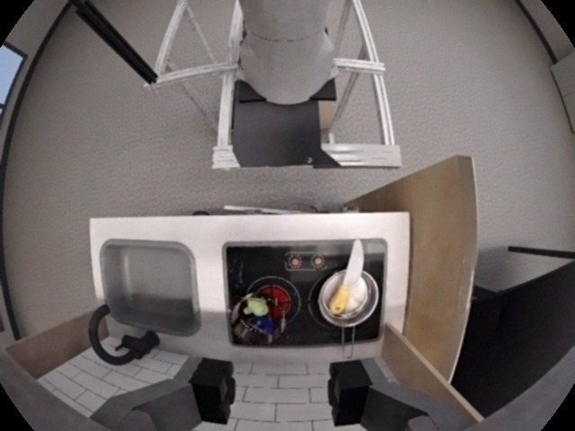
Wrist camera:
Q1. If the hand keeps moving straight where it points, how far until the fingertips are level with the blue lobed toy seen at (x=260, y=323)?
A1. 262 mm

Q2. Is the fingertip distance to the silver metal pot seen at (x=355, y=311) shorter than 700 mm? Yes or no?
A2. yes

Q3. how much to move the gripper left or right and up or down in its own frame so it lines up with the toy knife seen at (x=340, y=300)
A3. right by 86 mm, down by 70 mm

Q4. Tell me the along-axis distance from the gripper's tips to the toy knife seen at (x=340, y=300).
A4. 273 mm

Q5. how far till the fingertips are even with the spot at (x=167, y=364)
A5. 263 mm

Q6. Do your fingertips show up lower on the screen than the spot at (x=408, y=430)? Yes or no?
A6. no

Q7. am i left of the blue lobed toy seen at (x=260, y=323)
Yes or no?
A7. no

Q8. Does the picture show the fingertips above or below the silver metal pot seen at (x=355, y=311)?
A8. below

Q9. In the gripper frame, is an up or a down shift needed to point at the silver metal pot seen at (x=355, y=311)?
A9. down

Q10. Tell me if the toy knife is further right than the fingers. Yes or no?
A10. yes

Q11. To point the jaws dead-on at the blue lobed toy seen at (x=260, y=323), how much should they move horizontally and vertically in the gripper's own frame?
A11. left by 39 mm, down by 104 mm

